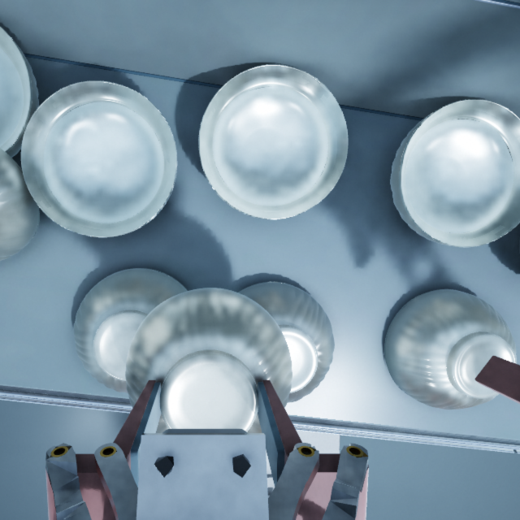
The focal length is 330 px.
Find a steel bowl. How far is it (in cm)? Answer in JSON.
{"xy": [71, 162], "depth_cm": 27.3}
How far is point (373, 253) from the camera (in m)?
0.317
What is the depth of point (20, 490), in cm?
141.1
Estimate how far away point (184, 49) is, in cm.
25.0
